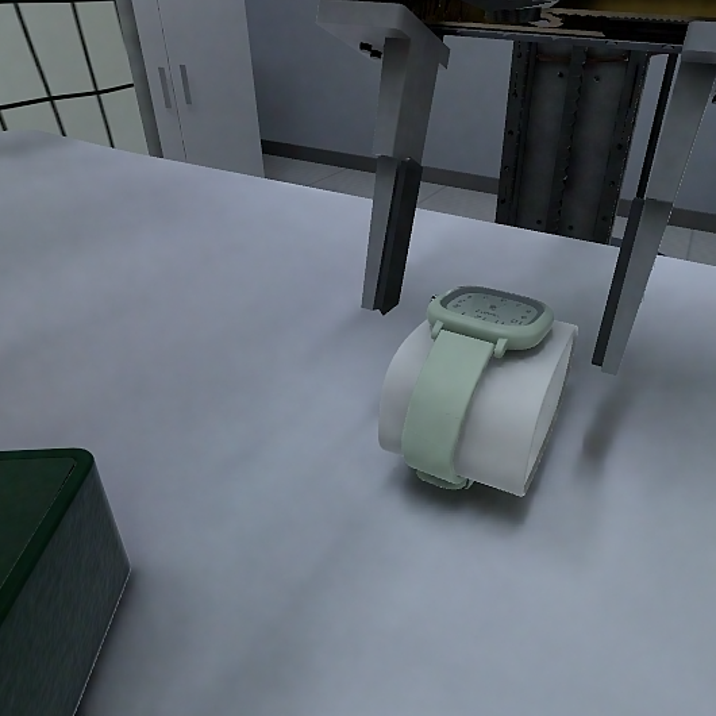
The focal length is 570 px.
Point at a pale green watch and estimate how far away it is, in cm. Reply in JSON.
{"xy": [454, 365], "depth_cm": 14.7}
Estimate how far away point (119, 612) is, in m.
0.135
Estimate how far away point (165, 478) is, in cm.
17.2
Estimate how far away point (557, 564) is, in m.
0.151
